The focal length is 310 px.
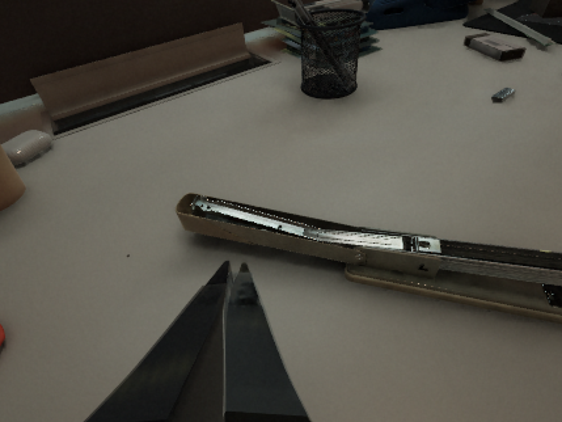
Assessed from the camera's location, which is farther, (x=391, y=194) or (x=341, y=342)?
(x=391, y=194)

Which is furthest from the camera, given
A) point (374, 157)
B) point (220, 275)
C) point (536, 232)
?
point (374, 157)

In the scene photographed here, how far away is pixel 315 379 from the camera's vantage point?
202 millimetres

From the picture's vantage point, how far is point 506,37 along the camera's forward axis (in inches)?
21.74

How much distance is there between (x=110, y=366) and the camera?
0.21 metres

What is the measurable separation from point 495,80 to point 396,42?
209mm

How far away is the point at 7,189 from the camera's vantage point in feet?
1.03

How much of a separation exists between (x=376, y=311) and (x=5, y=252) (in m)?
0.32

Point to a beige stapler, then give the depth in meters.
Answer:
(527, 287), 0.223 meters

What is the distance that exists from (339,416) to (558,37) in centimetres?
69.2

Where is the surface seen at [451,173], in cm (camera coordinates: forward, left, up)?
(31.6, -16.7, 4.1)

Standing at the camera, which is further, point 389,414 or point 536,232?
point 536,232

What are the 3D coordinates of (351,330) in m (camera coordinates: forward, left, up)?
(0.220, -0.045, -0.075)

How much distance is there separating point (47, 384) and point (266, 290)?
0.488ft

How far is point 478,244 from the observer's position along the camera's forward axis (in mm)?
218

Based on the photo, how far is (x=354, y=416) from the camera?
0.623ft

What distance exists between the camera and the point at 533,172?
12.20 inches

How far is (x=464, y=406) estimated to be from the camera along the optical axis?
0.625 feet

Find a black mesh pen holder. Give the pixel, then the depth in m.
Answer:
(324, 92), 0.432 m
